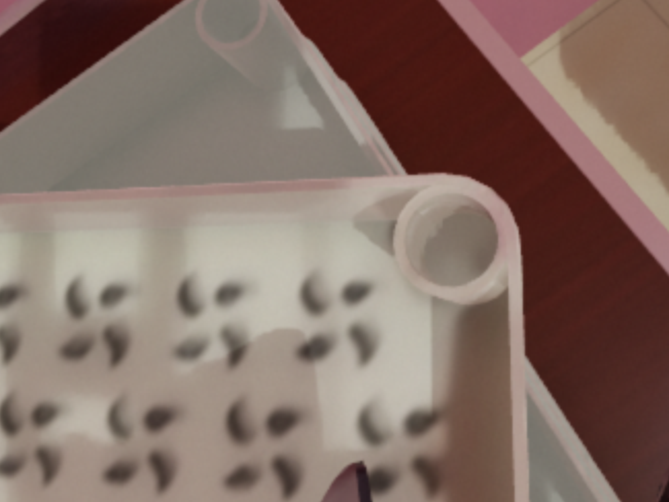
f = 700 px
4 centimeters: is the point at (515, 433) farther than that from the camera?
[a] Yes
[b] No

a

How far does the point at (1, 138) lie from the point of view of this shot?
[a] 9 centimeters
[b] 17 centimeters
[c] 70 centimeters
[d] 35 centimeters

b

depth check: the point at (548, 490) vs the point at (420, 435), which is farther
[a] the point at (420, 435)
[b] the point at (548, 490)

b

Quick one: depth of the point at (126, 225)?
[a] 4 centimeters
[b] 8 centimeters
[c] 15 centimeters

c

distance from camera to the point at (215, 239)?
[a] 29 centimeters
[b] 15 centimeters

b

Tell me the distance from the camera to the point at (206, 169).
[a] 10 centimeters
[b] 37 centimeters
[c] 19 centimeters

c

